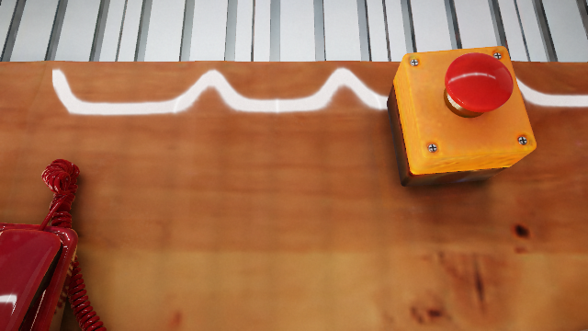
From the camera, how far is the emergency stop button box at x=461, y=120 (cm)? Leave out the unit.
25.8
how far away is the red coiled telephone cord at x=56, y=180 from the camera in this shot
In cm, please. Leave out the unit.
27.6
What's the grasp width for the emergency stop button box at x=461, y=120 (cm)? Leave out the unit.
9.2
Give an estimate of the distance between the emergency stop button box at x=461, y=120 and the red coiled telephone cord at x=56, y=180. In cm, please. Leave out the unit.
27.2
